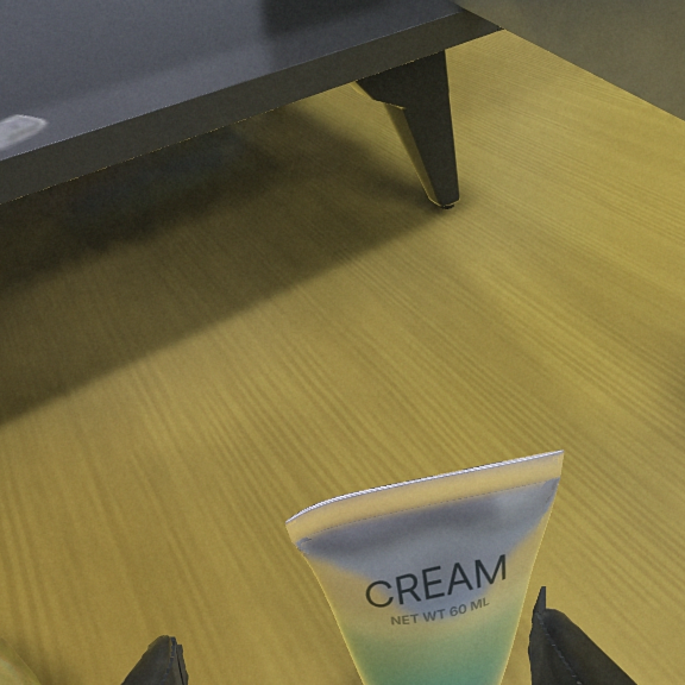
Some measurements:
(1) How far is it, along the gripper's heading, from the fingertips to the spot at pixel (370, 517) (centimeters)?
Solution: Around 2.5 centimeters to go.
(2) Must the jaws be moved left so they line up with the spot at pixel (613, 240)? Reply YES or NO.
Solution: NO.
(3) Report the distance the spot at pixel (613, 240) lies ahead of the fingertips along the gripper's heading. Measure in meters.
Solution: Something like 0.290 meters.
